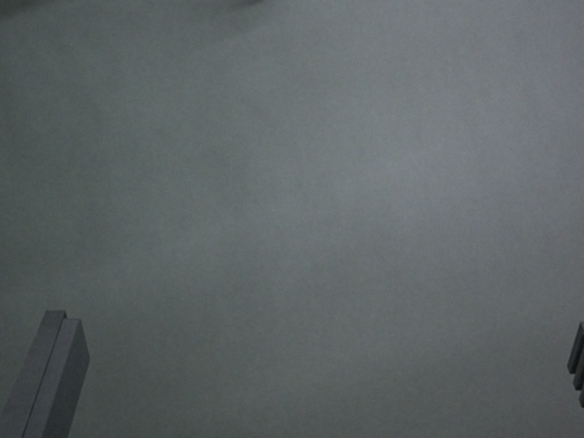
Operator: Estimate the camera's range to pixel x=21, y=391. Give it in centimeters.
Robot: 13.0 centimetres
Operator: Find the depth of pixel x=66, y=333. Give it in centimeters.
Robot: 14.1 centimetres
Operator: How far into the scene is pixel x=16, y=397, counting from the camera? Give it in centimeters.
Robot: 12.9 centimetres
